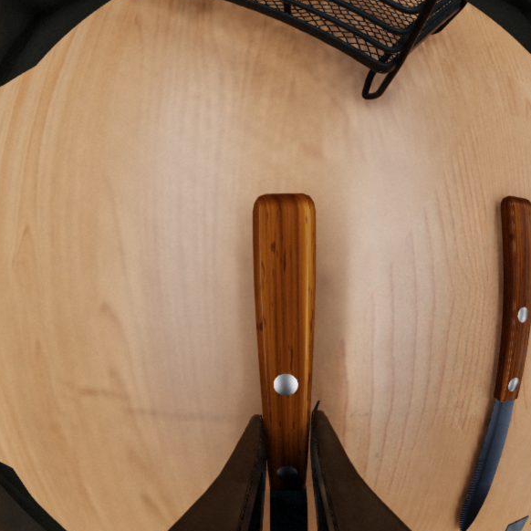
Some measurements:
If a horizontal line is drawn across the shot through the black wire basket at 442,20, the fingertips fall below it.
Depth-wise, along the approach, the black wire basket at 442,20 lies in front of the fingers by 2.2 inches.
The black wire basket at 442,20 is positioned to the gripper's right.
